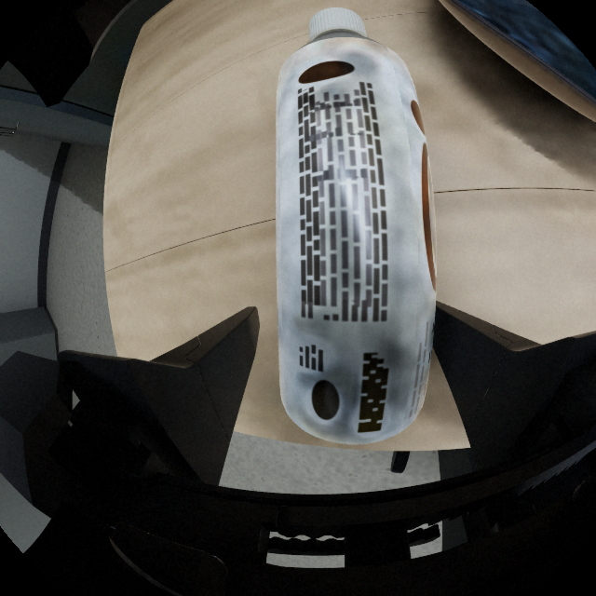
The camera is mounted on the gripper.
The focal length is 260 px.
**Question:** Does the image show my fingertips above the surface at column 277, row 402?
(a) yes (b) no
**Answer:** a

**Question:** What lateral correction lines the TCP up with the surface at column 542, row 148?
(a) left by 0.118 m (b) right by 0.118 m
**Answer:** b

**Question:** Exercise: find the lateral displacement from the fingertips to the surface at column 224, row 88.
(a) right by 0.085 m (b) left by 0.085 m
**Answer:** b

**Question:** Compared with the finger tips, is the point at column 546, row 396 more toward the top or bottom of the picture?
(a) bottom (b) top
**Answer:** a

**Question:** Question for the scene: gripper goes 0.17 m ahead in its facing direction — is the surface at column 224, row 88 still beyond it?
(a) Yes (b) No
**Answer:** b

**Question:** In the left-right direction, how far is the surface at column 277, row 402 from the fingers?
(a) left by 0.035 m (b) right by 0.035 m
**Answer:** a

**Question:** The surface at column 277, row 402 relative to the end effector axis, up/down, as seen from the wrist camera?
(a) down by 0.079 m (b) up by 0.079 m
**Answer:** a

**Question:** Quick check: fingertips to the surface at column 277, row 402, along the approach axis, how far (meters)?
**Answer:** 0.018 m

